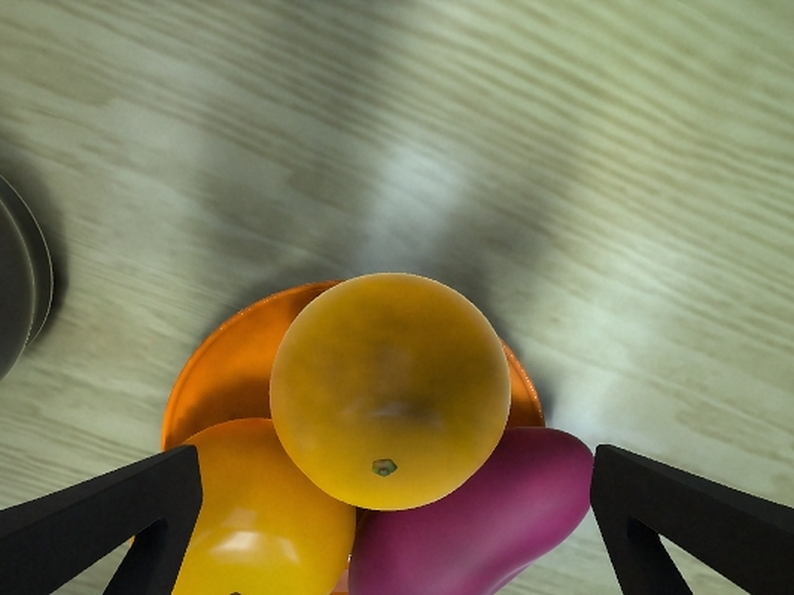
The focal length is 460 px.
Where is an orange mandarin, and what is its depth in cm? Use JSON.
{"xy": [349, 391], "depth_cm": 11.4}
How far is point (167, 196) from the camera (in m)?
0.167
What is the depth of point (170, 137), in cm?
16.2
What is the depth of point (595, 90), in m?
0.160
